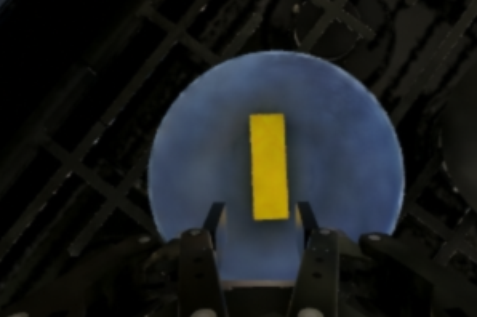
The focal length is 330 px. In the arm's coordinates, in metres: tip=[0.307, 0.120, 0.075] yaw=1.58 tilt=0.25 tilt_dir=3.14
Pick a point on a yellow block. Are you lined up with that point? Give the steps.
Yellow block: at (271, 176)
Spot straight below the gripper: (261, 207)
Gap right in the picture ≈ 0.007 m
Gap up in the picture ≈ 0.023 m
Picture right, in the arm's axes = (cos(yaw), sin(yaw)) = (cos(1.58), sin(1.58)) = (-0.009, 1.000)
Picture up, in the arm's axes = (-sin(yaw), cos(yaw)) = (-1.000, -0.009)
Move = gap right × picture right + gap up × picture up = 0.007 × (-0.009, 1.000) + 0.023 × (-1.000, -0.009) = (-0.023, 0.007) m
Goal = tip + move = (0.307, 0.120) + (-0.023, 0.007) = (0.284, 0.127) m
Length of the move = √((-0.023)² + 0.007²) = 0.024 m
Lined up (within 0.02 m)? 0.024 ≥ 0.02, so no
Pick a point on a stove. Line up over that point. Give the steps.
Stove: at (24, 149)
Spot straight below the gripper: (261, 207)
Gap right in the picture ≈ -0.208 m
Gap up in the picture ≈ 0.046 m
Picture right, in the arm's axes = (cos(yaw), sin(yaw)) = (cos(1.58), sin(1.58)) = (-0.009, 1.000)
Picture up, in the arm's axes = (-sin(yaw), cos(yaw)) = (-1.000, -0.009)
Move = gap right × picture right + gap up × picture up = -0.208 × (-0.009, 1.000) + 0.046 × (-1.000, -0.009) = (-0.044, -0.208) m
Goal = tip + move = (0.307, 0.120) + (-0.044, -0.208) = (0.263, -0.088) m
Length of the move = √((-0.044)² + (-0.208)²) = 0.213 m
Lined up before the move (within 0.02 m)? 0.213 ≥ 0.02, so no
